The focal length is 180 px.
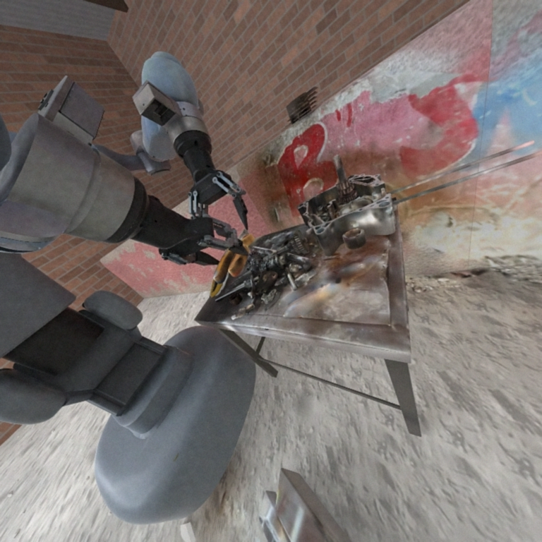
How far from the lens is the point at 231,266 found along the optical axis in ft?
0.972

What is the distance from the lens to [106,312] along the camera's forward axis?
0.449m

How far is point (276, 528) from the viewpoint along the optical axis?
0.404 metres

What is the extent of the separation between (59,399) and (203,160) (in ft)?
1.923

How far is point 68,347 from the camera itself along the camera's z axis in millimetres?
388

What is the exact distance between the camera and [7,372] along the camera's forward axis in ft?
1.171

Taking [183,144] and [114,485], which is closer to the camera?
[183,144]

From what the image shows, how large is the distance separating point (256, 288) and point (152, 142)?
0.436 m

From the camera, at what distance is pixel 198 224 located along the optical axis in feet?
0.718

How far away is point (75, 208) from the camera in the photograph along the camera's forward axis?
0.122 meters

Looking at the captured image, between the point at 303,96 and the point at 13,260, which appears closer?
the point at 13,260

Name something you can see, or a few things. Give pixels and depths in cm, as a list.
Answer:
- silver crankcase (370, 218): 35.1 cm
- gear shaft (346, 194): 44.3 cm
- orange handled pliers (236, 260): 30.5 cm
- dark oil pump plate (267, 284): 39.0 cm

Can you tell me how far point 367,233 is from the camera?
14.71 inches

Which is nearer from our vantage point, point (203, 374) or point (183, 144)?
point (183, 144)

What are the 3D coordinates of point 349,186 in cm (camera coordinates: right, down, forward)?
(19.3, -20.7, 43.1)

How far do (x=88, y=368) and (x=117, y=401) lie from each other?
21.3cm

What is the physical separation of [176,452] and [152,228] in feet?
1.997

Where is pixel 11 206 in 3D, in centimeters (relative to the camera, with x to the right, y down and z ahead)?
(-14.9, -3.7, 10.1)
